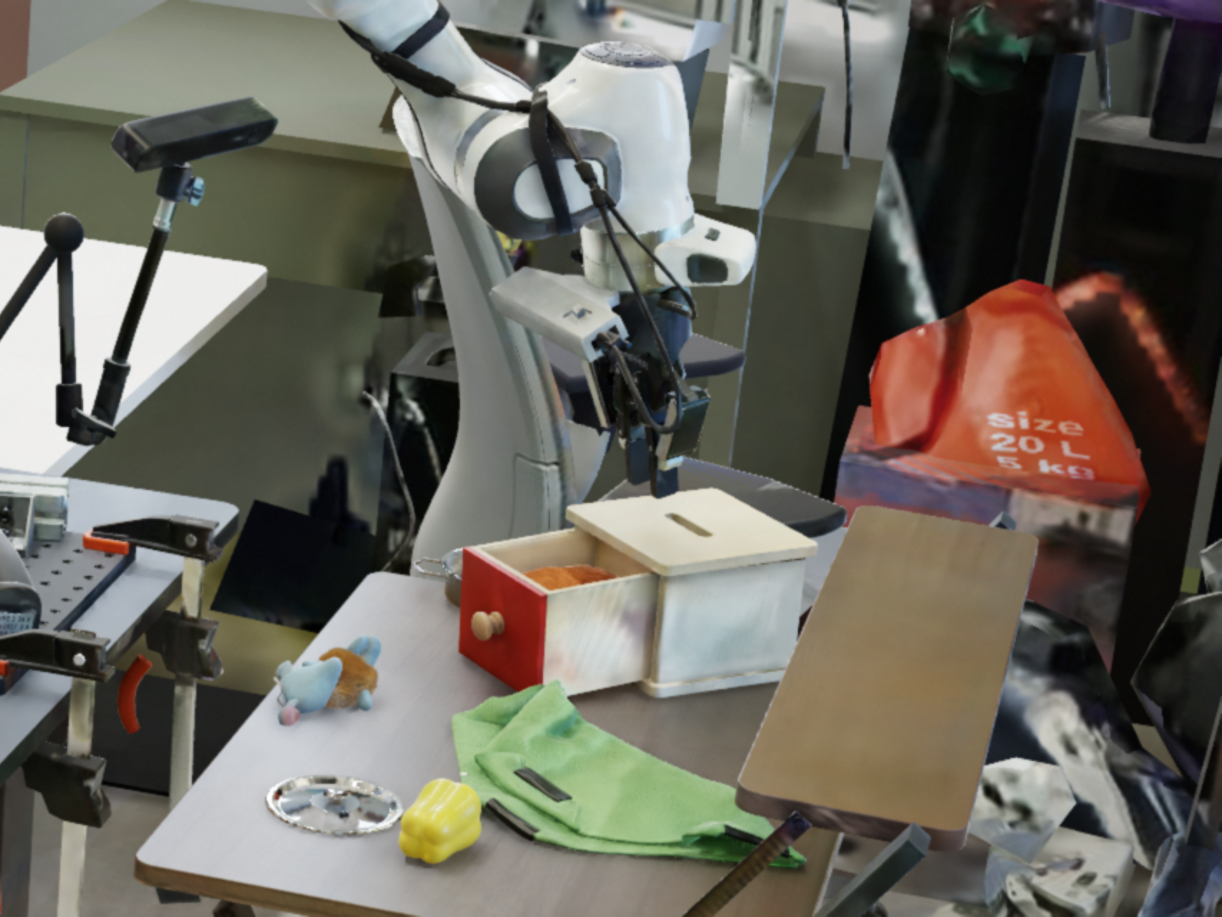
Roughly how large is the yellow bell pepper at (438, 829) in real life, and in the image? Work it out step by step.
Actual size: about 6.0 cm
Edges: (430, 862), (452, 782)
Size in the image = sqrt((452 - 430)^2 + (862 - 782)^2) = 83 px
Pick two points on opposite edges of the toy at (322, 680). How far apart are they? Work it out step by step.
Actual size: about 7.8 cm
Edges: (280, 689), (377, 670)
Size in the image = sqrt((377 - 280)^2 + (689 - 670)^2) = 99 px
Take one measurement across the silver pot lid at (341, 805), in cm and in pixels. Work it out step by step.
Actual size: about 9.8 cm
Edges: (266, 805), (403, 805)
Size in the image = 403 - 266 = 137 px
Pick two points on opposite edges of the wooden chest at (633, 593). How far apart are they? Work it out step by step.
Actual size: about 27.2 cm
Edges: (461, 593), (802, 593)
Size in the image = 802 - 461 = 341 px
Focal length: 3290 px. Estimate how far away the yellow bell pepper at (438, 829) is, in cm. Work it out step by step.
Distance = focal length * actual size / size in the image = 3290 * 6.0 / 83 = 237.8 cm
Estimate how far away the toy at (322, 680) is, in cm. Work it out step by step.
Distance = focal length * actual size / size in the image = 3290 * 7.8 / 99 = 259.2 cm
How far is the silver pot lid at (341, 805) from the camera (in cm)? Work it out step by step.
Distance = focal length * actual size / size in the image = 3290 * 9.8 / 137 = 235.3 cm
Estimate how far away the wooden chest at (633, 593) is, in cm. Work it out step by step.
Distance = focal length * actual size / size in the image = 3290 * 27.2 / 341 = 262.4 cm
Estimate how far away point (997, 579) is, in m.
2.531
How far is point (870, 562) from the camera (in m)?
2.536
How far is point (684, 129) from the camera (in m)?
2.450
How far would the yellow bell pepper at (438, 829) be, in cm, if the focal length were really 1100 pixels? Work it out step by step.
Distance = focal length * actual size / size in the image = 1100 * 6.0 / 83 = 79.5 cm
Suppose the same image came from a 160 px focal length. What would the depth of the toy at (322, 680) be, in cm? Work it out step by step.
Distance = focal length * actual size / size in the image = 160 * 7.8 / 99 = 12.6 cm
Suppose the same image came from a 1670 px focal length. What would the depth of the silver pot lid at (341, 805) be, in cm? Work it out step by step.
Distance = focal length * actual size / size in the image = 1670 * 9.8 / 137 = 119.5 cm
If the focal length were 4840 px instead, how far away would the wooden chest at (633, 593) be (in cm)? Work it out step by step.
Distance = focal length * actual size / size in the image = 4840 * 27.2 / 341 = 386.1 cm
